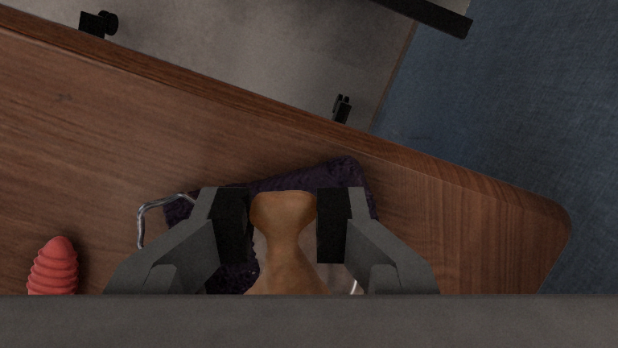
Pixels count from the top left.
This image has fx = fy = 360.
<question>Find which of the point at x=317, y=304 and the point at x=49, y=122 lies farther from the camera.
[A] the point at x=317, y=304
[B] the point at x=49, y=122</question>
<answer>B</answer>
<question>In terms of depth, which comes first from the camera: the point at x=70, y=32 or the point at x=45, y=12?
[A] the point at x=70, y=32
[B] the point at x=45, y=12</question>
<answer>A</answer>
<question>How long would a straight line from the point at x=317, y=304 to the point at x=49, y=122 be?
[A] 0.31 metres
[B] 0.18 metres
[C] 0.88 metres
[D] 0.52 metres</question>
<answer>B</answer>
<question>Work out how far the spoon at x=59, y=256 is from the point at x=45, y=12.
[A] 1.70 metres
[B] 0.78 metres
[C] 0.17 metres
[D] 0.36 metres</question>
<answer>B</answer>
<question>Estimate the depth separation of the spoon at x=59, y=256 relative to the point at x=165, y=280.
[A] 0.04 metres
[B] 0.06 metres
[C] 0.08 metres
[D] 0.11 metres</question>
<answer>D</answer>
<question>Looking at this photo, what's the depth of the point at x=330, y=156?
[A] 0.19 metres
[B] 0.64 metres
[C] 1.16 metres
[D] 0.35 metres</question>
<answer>A</answer>
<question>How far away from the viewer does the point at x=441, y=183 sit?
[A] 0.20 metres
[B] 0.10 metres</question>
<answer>A</answer>
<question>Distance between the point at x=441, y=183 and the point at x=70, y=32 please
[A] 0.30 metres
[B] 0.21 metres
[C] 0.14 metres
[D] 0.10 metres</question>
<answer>B</answer>
